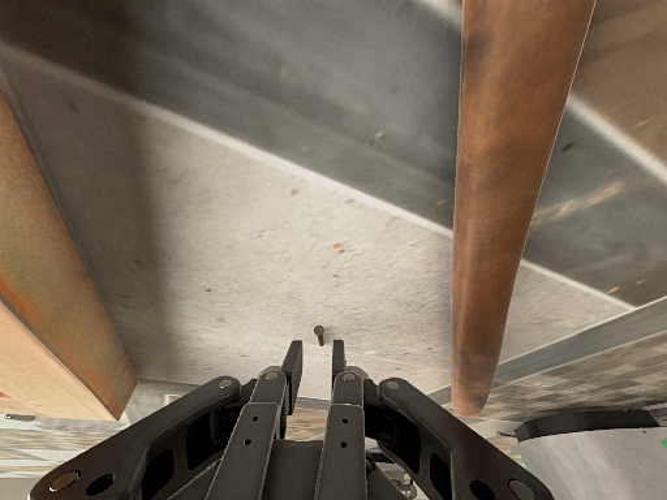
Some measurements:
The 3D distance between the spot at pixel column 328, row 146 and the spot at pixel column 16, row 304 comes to 12.0 cm.
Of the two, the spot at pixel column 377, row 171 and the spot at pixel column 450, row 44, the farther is the spot at pixel column 377, row 171.
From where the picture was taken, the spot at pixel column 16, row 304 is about 8.8 cm away.
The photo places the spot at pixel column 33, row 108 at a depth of 7.0 cm.
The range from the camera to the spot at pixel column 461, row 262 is 9.4 cm.
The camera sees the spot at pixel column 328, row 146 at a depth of 7.8 cm.
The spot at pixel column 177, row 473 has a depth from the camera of 8.8 cm.
